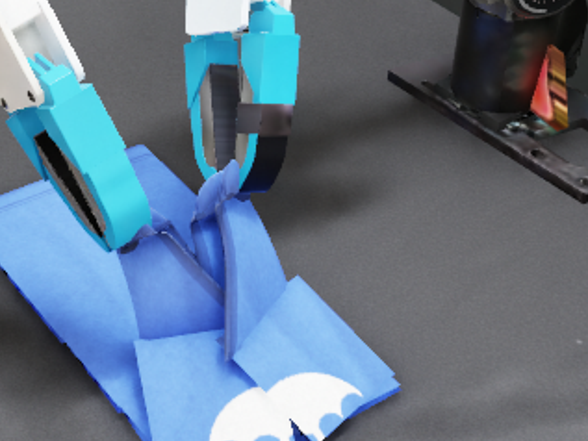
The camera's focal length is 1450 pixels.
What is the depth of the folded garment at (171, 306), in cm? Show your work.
Real span ≈ 14.3 cm
Edges: (86, 370), (267, 235)
Span in pixels = √((267 − 86)² + (370 − 235)²) = 226 px
Distance from the camera = focal length × real span ÷ span in pixels = 1450 × 14.3 ÷ 226 = 91.7 cm
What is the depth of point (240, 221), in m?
0.89
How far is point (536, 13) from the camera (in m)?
1.02
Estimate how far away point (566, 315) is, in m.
0.95
